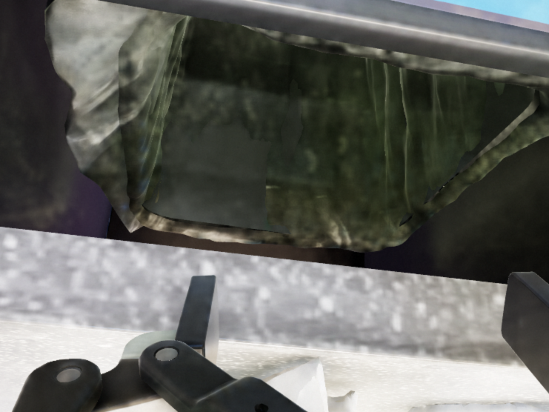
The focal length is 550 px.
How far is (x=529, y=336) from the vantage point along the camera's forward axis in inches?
5.84

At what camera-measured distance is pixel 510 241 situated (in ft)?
1.659

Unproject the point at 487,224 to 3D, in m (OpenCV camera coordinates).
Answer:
(0.214, 0.018, 0.548)

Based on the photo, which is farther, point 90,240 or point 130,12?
point 130,12

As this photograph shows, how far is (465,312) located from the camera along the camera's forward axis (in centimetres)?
21.4

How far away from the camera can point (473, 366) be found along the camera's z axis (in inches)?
8.21

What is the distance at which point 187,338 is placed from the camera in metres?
0.123

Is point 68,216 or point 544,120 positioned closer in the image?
point 544,120

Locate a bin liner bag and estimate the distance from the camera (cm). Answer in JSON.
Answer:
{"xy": [373, 153], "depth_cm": 71.4}

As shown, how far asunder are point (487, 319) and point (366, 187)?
0.496 m

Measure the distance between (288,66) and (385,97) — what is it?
149 millimetres

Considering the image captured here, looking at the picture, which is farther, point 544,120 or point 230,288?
point 544,120

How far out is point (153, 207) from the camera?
0.639 metres

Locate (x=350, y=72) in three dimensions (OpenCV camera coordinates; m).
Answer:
(0.108, -0.190, 0.780)

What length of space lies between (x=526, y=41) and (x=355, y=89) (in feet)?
1.540

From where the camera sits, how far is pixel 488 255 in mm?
540

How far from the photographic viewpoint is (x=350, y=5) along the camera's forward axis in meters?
0.294

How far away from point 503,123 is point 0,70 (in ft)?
1.247
